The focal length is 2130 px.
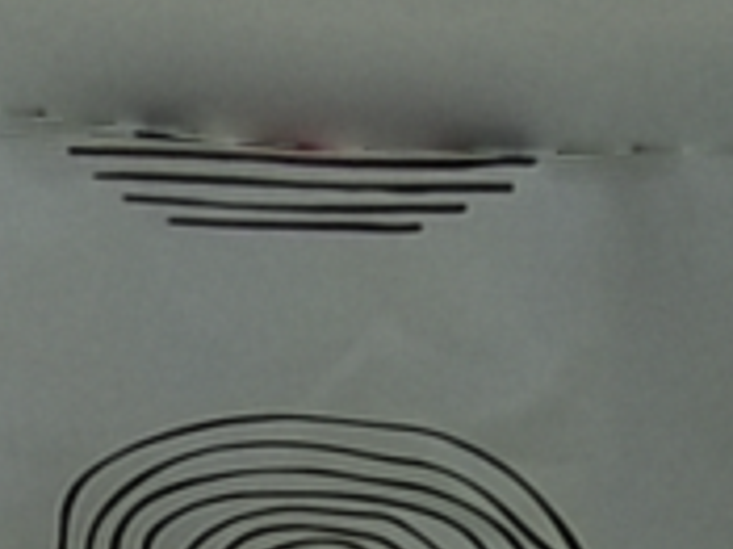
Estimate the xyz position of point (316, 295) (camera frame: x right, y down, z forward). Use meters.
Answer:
(-0.013, 0.005, 0.530)

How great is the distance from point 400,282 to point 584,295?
45mm

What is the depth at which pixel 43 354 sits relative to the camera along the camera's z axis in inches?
21.65

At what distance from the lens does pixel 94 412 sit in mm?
556

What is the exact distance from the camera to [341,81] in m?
0.504

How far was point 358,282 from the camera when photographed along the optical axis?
527 millimetres

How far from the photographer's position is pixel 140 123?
516 millimetres

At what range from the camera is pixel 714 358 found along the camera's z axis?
1.758 feet

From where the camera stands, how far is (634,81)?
1.638 ft

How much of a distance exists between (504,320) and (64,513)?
0.450 feet

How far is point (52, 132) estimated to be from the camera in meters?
0.521

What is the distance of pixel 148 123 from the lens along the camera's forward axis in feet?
1.692

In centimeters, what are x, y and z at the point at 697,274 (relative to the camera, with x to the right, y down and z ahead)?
(8.0, 0.0, 52.4)

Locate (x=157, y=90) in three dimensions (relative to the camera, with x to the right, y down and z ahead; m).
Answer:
(-0.050, -0.044, 0.511)
